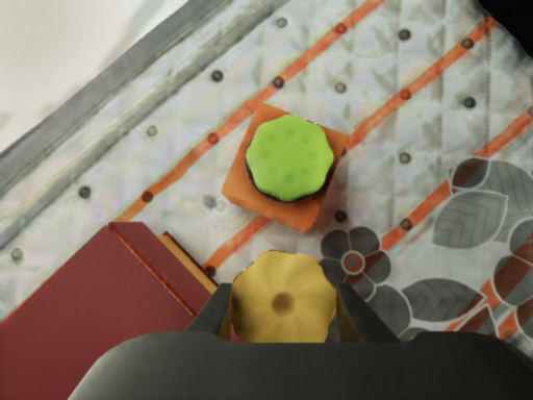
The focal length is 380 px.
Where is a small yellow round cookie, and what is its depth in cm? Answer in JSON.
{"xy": [271, 300], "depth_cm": 14.3}
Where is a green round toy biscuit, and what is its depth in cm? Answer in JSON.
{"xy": [286, 148], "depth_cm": 20.3}
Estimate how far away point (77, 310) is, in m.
0.169
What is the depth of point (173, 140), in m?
0.284
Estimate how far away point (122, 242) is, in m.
0.173
